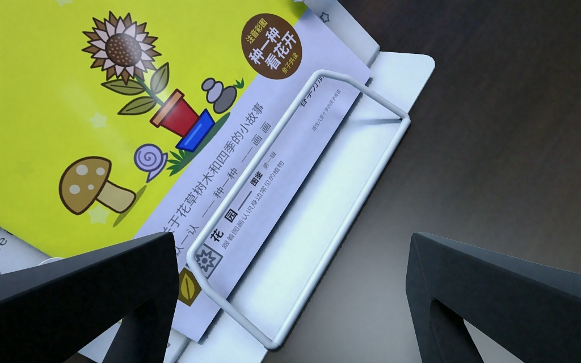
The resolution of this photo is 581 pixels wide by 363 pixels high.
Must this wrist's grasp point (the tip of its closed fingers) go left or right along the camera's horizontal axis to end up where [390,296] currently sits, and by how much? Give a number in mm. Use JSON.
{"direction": "right", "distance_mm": 38}

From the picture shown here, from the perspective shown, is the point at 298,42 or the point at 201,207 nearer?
the point at 201,207

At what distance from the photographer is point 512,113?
0.18 metres

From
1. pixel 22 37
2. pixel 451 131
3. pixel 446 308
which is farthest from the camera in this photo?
pixel 451 131

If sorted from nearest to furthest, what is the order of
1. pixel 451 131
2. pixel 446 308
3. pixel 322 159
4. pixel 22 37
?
pixel 446 308
pixel 22 37
pixel 451 131
pixel 322 159

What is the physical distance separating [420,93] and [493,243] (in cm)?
8.8

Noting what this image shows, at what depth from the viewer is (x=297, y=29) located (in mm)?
204

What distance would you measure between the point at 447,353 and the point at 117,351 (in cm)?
5.5

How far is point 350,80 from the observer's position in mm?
188

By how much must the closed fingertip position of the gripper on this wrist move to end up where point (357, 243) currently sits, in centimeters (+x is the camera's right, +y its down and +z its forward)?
(2.8, 1.0, 8.9)

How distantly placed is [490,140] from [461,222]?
0.04 metres

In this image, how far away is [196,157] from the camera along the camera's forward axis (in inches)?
6.97

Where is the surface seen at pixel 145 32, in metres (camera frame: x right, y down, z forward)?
(-0.060, -0.062, 0.169)

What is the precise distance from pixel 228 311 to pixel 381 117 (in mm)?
119

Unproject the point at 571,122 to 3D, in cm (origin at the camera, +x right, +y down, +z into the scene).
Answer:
(11.3, -2.4, 16.4)

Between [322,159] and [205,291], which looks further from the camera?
[322,159]

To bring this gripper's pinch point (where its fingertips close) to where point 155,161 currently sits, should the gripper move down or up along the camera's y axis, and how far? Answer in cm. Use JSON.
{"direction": "up", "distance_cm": 2.5}

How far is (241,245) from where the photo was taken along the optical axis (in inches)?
7.29

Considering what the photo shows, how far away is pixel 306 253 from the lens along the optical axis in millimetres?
182

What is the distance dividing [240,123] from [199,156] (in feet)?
0.08

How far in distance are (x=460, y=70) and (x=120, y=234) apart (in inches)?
6.94

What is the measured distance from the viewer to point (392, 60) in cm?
22.7

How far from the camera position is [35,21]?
0.15 m

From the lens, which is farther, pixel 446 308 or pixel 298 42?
pixel 298 42

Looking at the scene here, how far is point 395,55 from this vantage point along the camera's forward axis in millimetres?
228

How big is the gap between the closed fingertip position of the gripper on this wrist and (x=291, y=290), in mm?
93

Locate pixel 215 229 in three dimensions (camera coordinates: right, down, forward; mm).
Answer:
(-33, 21, 180)
